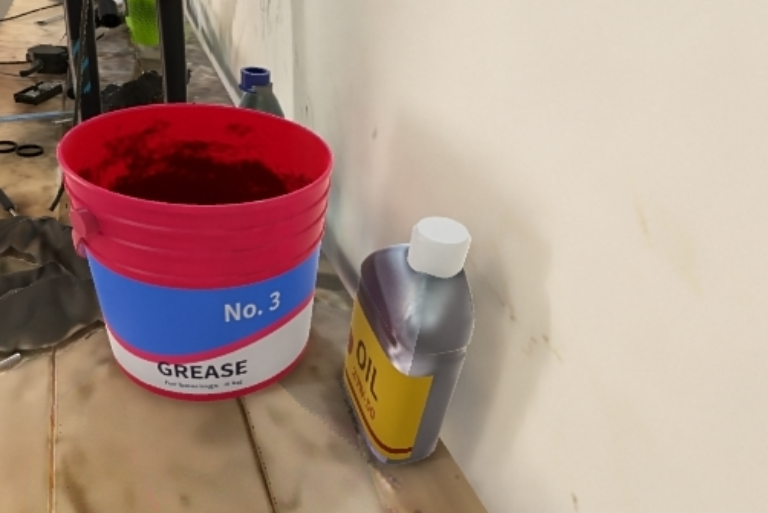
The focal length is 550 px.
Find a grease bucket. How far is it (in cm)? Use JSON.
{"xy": [176, 184], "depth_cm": 53.2}
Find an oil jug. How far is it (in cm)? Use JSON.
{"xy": [387, 372], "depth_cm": 39.6}
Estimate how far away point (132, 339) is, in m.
0.434
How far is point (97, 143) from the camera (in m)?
0.450
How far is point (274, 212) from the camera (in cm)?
38.4
